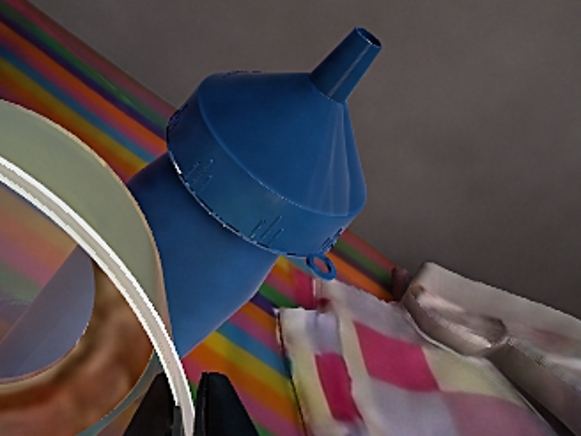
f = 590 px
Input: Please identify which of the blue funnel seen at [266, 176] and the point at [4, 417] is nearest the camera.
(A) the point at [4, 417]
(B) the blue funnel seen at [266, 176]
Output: A
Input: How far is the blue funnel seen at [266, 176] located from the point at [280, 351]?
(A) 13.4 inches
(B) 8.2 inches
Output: A
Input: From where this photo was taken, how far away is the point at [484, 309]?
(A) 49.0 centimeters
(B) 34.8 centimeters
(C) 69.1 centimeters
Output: C
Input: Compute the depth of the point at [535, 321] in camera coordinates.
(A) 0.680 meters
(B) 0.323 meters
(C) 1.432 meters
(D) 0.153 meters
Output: A
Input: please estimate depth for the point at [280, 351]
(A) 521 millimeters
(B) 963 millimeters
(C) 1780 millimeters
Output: A
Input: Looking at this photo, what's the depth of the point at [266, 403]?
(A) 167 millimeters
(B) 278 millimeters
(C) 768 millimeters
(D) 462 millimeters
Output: D
